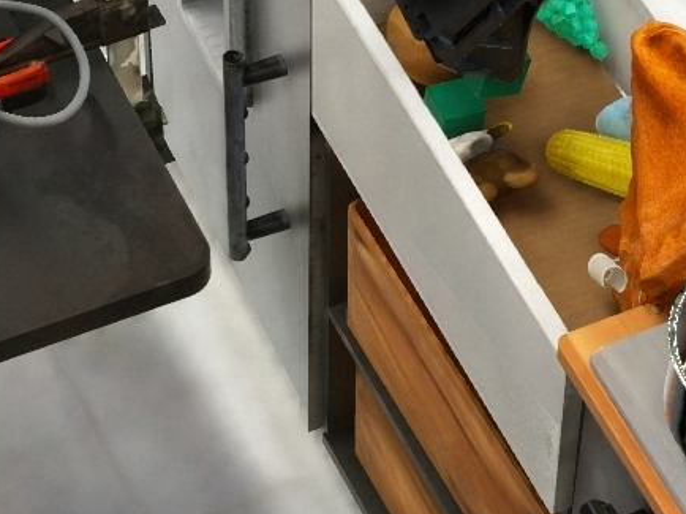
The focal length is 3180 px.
How far away does pixel (222,370) sit from the point where this was shot? Roughly is fine. Answer in a sentence. Answer: The scene depth at pixel (222,370) is 2.5 m.
distance from camera to pixel (103,426)? Roughly is fine. Answer in a sentence. Answer: The z-distance from the camera to pixel (103,426) is 2.4 m.
Quick one: depth of pixel (237,320)? Roughly is fine. Answer in a sentence. Answer: From the viewpoint of this photo, pixel (237,320) is 2.5 m away.
Estimate depth: pixel (263,312). Roughly is fine. Answer in a sentence. Answer: The estimated depth of pixel (263,312) from the camera is 2.4 m.
Depth estimate for pixel (278,462), please. Roughly is fine. Answer in a sentence. Answer: The distance from the camera to pixel (278,462) is 2.4 m.
what is distance of pixel (59,378) to the camera
Roughly is fine. Answer in a sentence. Answer: In camera coordinates, pixel (59,378) has a depth of 2.5 m.
Taking depth into account, what's the distance between pixel (59,378) and pixel (329,334)? Roughly is fine. Answer in a sentence. Answer: Pixel (59,378) and pixel (329,334) sit about 0.3 m from each other.
Pixel (329,334) — depth? Roughly is fine. Answer in a sentence. Answer: Pixel (329,334) has a depth from the camera of 2.3 m.
